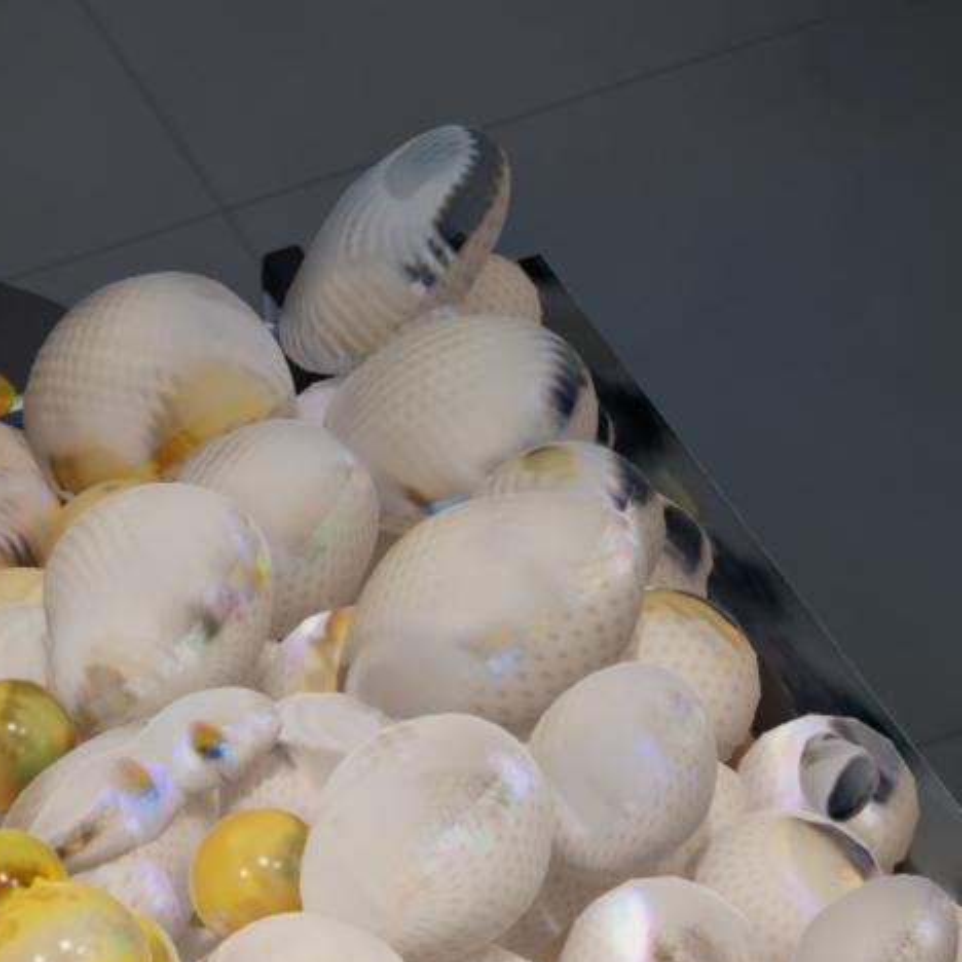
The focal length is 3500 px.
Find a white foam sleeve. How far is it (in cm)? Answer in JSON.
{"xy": [344, 311], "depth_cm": 160.9}
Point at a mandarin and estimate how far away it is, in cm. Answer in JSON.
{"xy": [50, 950], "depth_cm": 119.7}
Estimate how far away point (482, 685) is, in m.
1.394
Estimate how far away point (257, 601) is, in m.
1.430
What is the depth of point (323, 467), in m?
1.498
